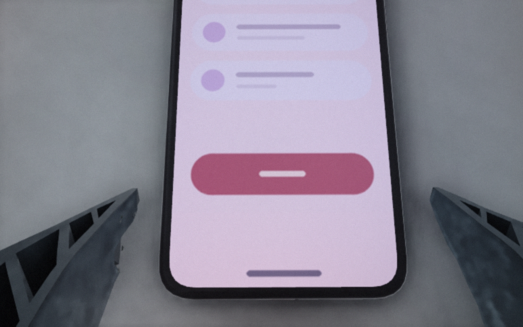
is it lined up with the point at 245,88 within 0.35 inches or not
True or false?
false
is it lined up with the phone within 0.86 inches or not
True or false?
true
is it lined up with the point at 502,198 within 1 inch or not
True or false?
false
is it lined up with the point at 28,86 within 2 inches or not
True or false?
false
